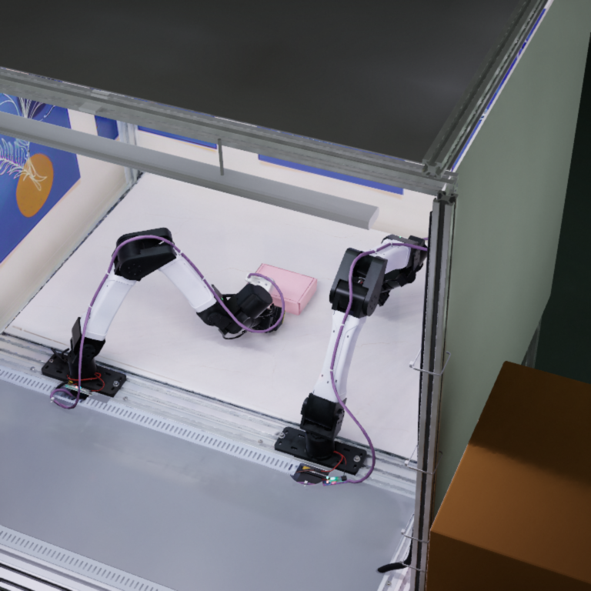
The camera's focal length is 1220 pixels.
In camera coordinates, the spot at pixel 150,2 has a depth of 2.21 m.
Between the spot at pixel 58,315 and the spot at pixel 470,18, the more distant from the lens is the spot at pixel 58,315.
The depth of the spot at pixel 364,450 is 2.70 m.
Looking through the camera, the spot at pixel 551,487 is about 1.97 m away.
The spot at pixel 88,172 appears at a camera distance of 3.32 m.
